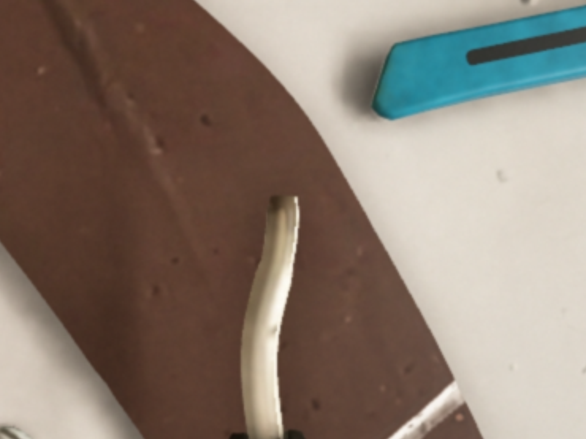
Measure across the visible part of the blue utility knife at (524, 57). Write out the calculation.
Real size ≈ 2.3 cm
Endpoints: (517, 19), (531, 88)
Size in pixels = √((531 − 517)² + (88 − 19)²) = 70 px
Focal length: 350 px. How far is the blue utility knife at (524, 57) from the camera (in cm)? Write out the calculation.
Depth = focal length × real size ÷ size in pixels = 350 × 2.3 ÷ 70 = 11.5 cm
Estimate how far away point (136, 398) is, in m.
0.118
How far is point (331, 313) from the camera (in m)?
0.116
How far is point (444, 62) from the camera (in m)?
0.118
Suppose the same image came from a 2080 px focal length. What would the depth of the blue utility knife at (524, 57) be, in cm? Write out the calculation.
Depth = focal length × real size ÷ size in pixels = 2080 × 2.3 ÷ 70 = 68.3 cm
